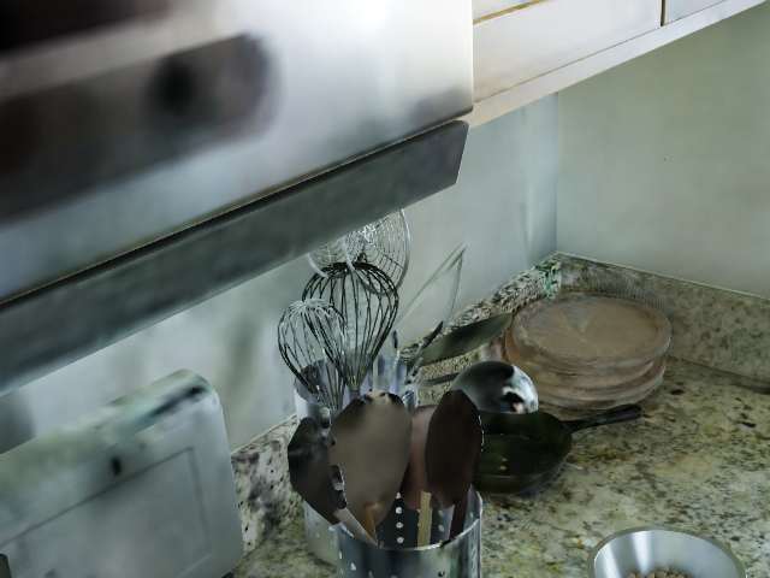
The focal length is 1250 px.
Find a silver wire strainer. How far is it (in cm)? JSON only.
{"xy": [408, 237], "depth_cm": 123.2}
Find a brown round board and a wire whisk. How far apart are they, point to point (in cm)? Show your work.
Brown round board: at (604, 323), depth ~ 154.8 cm
Wire whisk: at (338, 401), depth ~ 115.5 cm
Gap in the image plane ~ 32.1 cm
Depth gap = 154.8 - 115.5 = 39.3 cm
Straight-line distance = sqrt(gap in the image plane**2 + depth gap**2) = sqrt(32.1**2 + 39.3**2) = 50.7 cm
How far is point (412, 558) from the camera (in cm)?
94.7
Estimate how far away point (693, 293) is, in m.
1.557
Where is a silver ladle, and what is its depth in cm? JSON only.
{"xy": [502, 385], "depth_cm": 107.7}
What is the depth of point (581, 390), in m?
1.470
